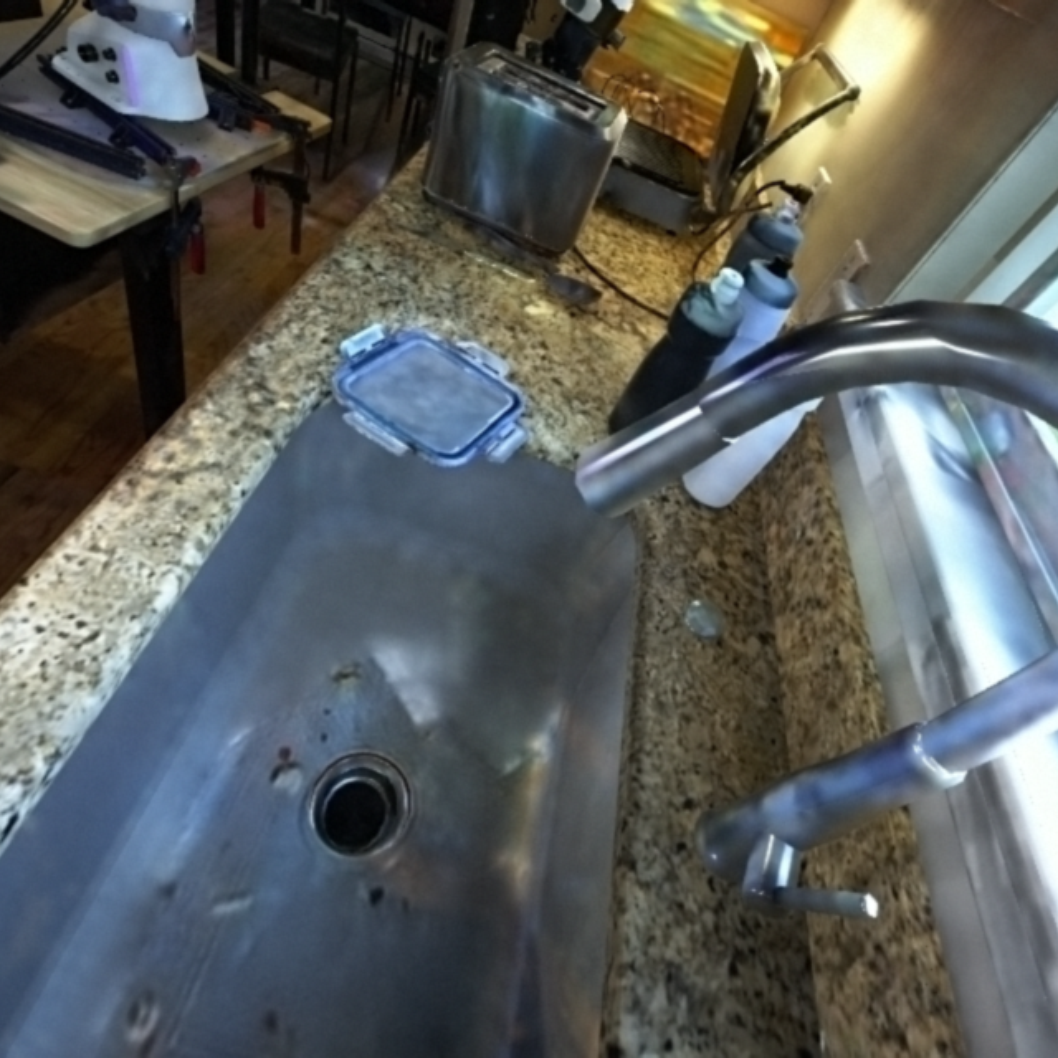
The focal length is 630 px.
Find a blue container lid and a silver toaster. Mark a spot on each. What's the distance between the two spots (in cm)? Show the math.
Blue container lid: at (465, 415), depth ≈ 69.9 cm
Silver toaster: at (490, 111), depth ≈ 87.2 cm
Offset across the image ≈ 45.4 cm
Depth offset = 87.2 - 69.9 = 17.3 cm
Straight-line distance = √(offset across the image² + depth offset²) = √(45.4² + 17.3²) = 48.6 cm
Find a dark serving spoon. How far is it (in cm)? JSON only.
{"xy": [574, 295], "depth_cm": 95.4}
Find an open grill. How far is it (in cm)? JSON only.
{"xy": [728, 154], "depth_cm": 114.9}
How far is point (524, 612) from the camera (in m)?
0.88
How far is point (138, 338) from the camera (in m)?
1.15
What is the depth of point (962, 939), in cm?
38.4
